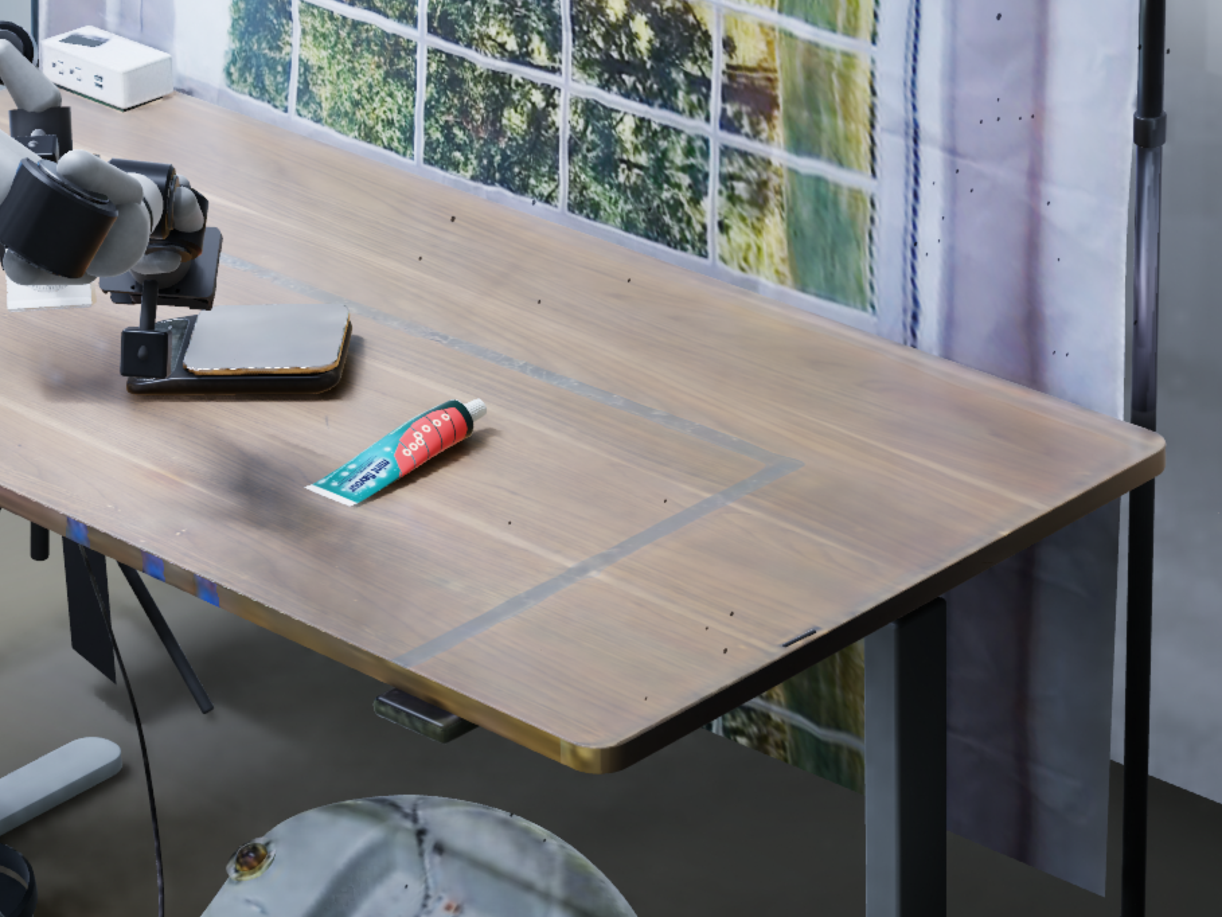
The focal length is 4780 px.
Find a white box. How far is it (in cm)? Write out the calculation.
Position in the image: (129, 81)
Edges: (39, 44), (172, 92)
Apparent size = √((172 - 39)² + (92 - 44)²) = 141 px
Actual size ≈ 15.8 cm
Depth = focal length · actual size / apparent size = 4780 · 15.8 / 141 = 535.6 cm
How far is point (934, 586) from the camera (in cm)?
402.7
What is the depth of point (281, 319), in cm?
447.5
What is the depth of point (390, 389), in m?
4.399
